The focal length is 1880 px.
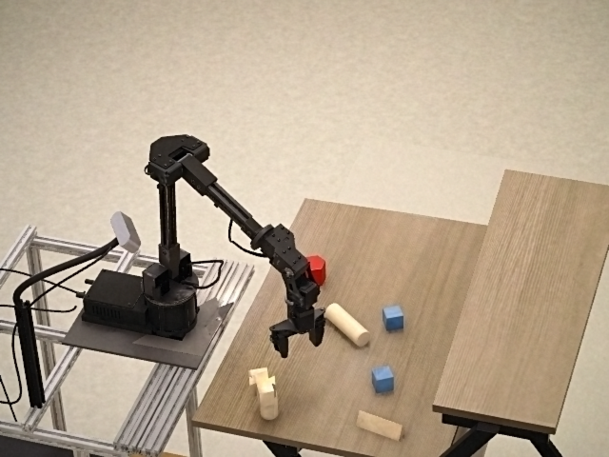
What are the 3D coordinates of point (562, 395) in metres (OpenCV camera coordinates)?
(0.406, 0.262, 2.952)

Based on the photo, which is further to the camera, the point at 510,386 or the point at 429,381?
the point at 429,381

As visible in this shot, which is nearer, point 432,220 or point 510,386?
point 510,386

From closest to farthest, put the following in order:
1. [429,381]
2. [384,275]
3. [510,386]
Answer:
1. [510,386]
2. [429,381]
3. [384,275]

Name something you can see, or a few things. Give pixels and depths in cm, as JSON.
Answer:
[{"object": "cream triangular block", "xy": [373, 425], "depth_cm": 309.6}, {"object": "blue cube", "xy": [384, 376], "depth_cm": 315.8}]

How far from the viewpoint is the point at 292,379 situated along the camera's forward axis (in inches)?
126.14

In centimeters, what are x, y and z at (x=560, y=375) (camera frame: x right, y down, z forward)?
(40.8, 23.4, 298.8)

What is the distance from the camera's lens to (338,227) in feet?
11.577

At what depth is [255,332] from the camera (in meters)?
3.301

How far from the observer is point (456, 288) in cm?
337.8

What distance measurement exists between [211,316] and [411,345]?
1.182 ft

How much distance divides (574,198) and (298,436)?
67.9 centimetres

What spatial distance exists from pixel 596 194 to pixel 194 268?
0.747m

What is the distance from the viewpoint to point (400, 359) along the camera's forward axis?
3236mm

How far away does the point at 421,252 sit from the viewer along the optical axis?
3.462m

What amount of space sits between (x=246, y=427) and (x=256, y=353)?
18.3cm

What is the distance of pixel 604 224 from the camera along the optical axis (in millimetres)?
3288

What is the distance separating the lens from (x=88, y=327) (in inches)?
130.72
